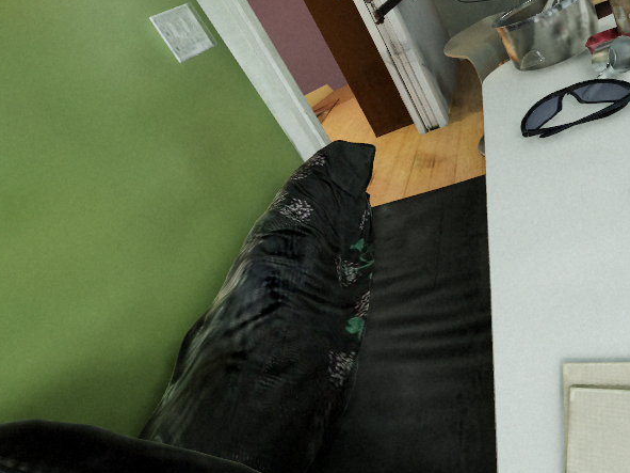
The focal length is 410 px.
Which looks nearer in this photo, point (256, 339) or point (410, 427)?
point (410, 427)

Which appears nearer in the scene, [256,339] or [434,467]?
[434,467]

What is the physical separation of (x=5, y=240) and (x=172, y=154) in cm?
36.7

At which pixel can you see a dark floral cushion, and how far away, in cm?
[305, 345], 69.4 cm

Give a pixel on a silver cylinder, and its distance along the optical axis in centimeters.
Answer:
(624,2), 57.9 centimeters

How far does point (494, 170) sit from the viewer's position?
58.5 cm

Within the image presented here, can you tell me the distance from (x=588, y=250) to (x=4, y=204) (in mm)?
756

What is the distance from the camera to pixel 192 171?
908 millimetres

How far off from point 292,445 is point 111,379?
31.1cm

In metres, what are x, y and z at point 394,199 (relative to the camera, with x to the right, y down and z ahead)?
(0.420, -0.223, 2.209)

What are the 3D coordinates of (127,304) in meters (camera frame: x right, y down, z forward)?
(-0.333, 0.113, 0.726)

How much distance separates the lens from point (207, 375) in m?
0.64

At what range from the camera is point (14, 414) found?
1.868 ft

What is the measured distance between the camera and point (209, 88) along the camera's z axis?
1014 mm

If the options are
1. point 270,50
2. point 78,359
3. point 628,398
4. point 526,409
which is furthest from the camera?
point 270,50

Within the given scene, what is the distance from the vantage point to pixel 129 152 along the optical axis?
78.9 cm

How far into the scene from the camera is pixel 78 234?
2.230ft

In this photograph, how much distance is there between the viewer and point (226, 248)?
0.94 metres

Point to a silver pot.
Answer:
(527,25)

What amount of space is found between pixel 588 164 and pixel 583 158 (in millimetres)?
18
